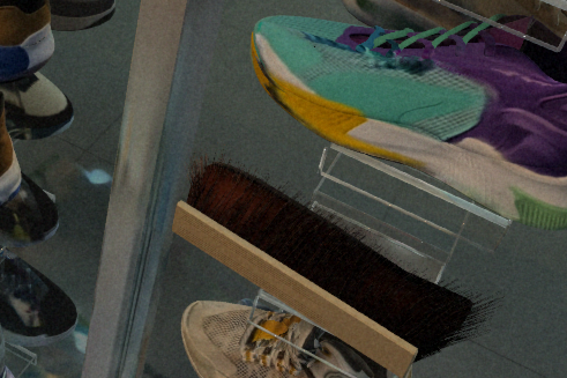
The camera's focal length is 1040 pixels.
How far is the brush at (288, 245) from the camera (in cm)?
79.5
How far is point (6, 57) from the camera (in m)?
0.881
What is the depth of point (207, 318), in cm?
92.6
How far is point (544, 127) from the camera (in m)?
0.619
